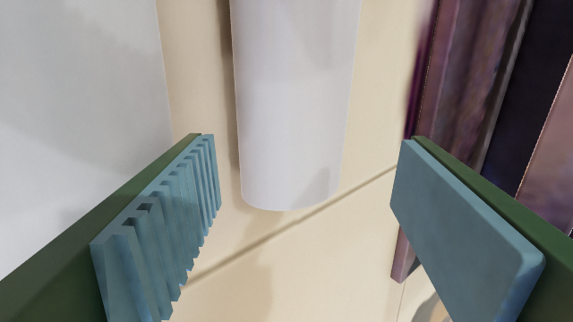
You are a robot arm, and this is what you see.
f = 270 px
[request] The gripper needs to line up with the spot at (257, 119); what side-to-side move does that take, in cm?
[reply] left by 1.8 centimeters
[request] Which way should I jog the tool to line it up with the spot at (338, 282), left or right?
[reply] right
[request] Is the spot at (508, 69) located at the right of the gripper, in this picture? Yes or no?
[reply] yes
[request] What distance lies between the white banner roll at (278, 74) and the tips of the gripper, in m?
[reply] 0.038 meters
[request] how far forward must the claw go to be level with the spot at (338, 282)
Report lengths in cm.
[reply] 11.8 centimeters
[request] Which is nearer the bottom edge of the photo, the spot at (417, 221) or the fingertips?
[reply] the spot at (417, 221)
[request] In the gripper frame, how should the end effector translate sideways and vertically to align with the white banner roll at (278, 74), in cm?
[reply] left by 0.9 centimeters and up by 2.5 centimeters
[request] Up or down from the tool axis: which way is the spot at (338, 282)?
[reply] down
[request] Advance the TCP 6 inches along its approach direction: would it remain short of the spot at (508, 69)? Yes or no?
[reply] yes
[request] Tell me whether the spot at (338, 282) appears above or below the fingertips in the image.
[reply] below
